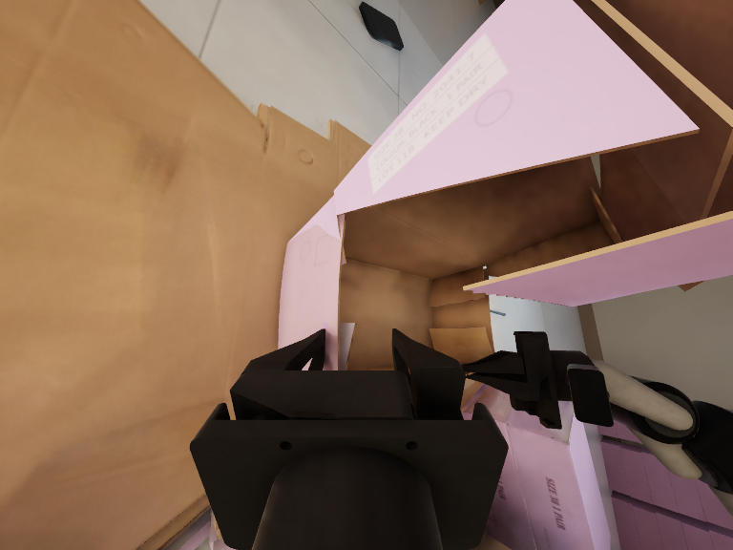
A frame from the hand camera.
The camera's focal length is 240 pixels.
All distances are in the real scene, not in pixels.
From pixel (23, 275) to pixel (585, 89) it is 29.6 centimeters.
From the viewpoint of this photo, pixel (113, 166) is 18.1 centimeters away.
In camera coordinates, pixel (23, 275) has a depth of 14.6 centimeters.
